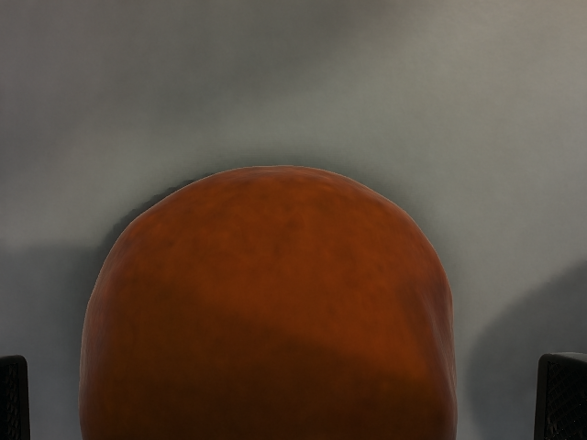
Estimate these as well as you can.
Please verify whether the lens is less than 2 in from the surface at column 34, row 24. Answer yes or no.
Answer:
No
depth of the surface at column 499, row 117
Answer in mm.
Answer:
~125 mm
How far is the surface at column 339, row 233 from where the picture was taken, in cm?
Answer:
~9.8 cm
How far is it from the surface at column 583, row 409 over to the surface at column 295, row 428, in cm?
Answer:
~5.0 cm
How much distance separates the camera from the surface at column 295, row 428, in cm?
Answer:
~7.5 cm
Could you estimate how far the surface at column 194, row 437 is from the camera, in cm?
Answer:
~7.7 cm
